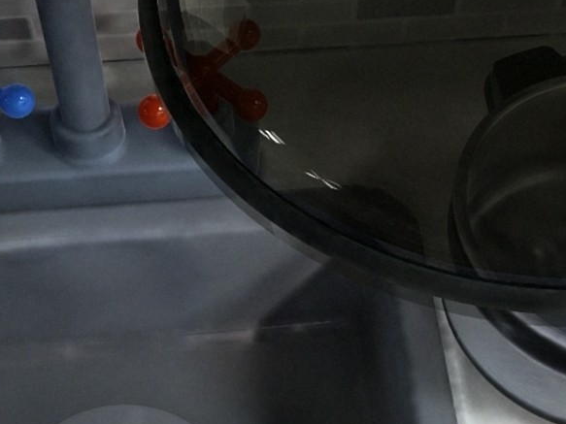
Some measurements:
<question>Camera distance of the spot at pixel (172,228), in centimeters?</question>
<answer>~45.8 centimeters</answer>
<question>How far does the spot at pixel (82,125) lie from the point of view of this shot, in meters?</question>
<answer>~0.437 meters</answer>
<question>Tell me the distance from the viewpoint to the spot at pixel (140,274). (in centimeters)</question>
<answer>~47.6 centimeters</answer>
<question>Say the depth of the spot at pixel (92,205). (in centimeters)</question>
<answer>~46.4 centimeters</answer>
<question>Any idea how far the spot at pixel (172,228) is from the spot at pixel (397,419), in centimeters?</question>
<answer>~11.3 centimeters</answer>
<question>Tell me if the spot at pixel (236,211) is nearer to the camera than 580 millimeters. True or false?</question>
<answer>True</answer>
